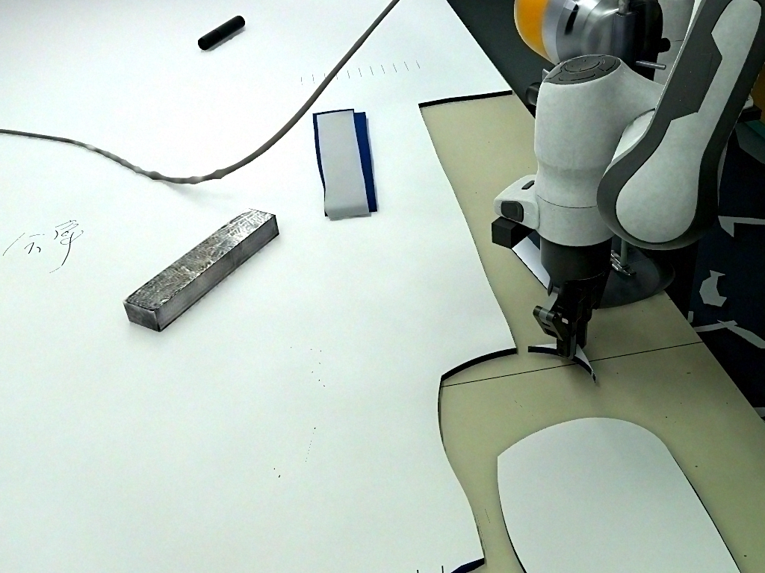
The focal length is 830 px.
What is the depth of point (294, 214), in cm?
131.3
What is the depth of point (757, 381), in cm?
205.9
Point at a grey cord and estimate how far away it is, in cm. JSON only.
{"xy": [276, 138], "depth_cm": 125.7}
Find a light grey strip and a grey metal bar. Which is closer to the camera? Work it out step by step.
Light grey strip: at (346, 166), depth: about 140.4 cm
Grey metal bar: at (208, 272), depth: about 114.9 cm
Comparison: 114.9 < 140.4
Closer to the camera: grey metal bar
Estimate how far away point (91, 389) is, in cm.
101.5
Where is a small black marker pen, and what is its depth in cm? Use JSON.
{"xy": [223, 30], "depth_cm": 202.5}
